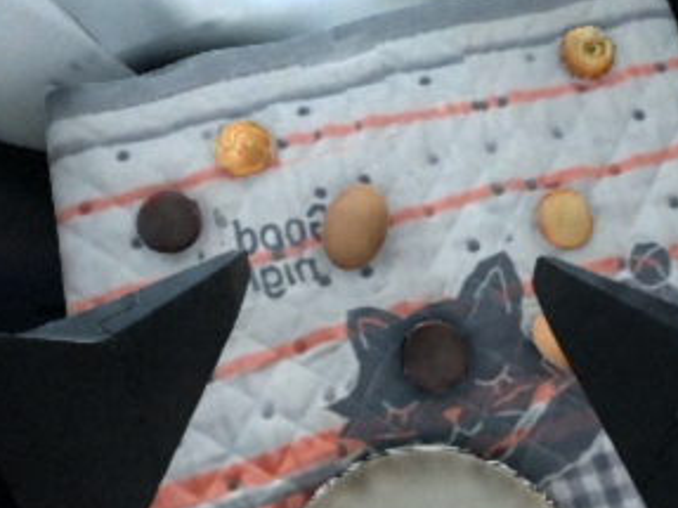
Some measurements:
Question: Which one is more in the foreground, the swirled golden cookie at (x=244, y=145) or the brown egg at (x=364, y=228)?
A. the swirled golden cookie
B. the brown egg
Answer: B

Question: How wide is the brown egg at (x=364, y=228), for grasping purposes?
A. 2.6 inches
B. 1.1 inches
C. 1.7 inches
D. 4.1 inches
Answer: C

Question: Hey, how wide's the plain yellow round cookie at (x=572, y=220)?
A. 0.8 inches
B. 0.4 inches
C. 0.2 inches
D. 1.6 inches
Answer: D

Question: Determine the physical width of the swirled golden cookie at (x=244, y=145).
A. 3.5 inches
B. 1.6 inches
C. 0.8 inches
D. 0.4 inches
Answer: B

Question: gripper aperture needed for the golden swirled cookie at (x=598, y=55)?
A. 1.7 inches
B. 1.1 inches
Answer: A

